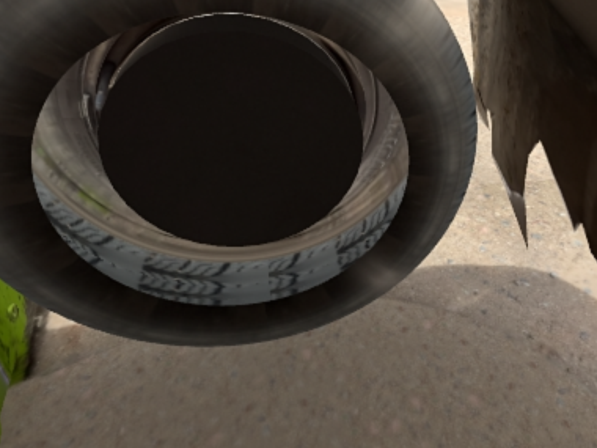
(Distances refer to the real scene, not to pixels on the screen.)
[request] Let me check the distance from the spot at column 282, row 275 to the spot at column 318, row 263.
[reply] About 7.3 centimetres
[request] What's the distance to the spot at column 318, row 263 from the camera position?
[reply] About 93.2 centimetres
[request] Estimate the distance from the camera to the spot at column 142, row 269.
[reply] About 89.1 centimetres
